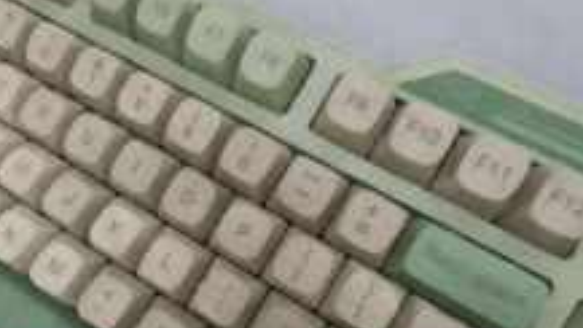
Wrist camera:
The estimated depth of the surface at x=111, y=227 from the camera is 11 cm.
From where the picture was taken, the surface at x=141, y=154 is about 12 cm away.
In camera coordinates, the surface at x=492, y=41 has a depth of 17 cm.
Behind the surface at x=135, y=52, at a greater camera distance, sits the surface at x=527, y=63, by 3 cm.
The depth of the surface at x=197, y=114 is 12 cm.
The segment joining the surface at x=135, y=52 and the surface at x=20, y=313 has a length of 9 cm.
